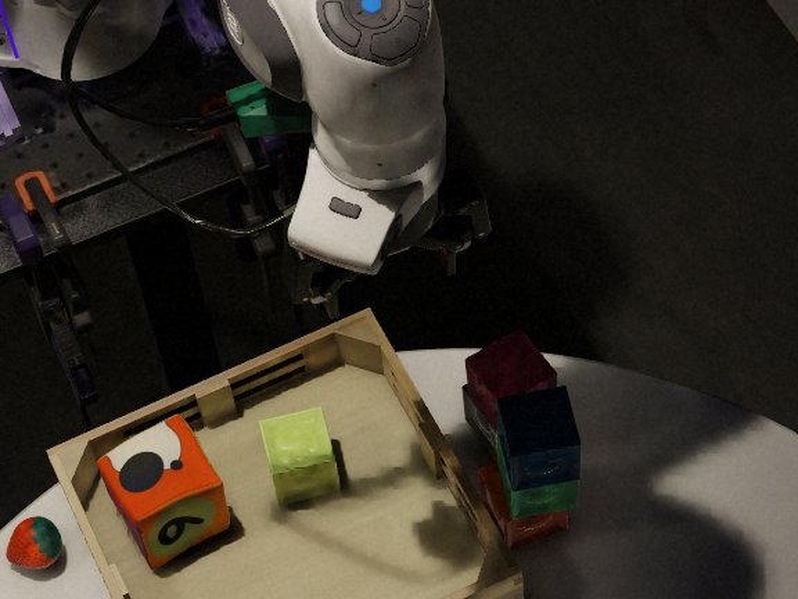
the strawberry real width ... 0.04m
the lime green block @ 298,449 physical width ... 0.05m
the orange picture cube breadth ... 0.08m
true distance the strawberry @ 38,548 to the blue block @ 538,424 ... 0.43m
